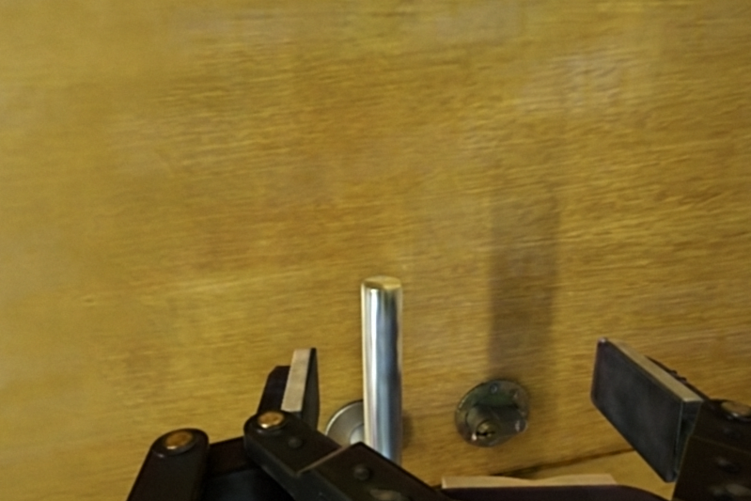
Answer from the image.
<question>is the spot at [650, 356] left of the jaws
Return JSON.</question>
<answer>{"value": false}</answer>
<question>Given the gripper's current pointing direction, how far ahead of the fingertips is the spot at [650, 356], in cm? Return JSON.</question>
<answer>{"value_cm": 14.1}</answer>
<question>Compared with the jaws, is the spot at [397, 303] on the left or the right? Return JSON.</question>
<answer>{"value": "left"}</answer>
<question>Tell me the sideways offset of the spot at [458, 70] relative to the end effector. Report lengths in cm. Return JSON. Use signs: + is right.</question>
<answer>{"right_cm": 2.1}</answer>
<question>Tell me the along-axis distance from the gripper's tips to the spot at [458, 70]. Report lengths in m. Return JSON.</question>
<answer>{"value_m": 0.105}</answer>
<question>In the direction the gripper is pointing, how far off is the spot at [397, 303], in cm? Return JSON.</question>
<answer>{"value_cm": 4.8}</answer>
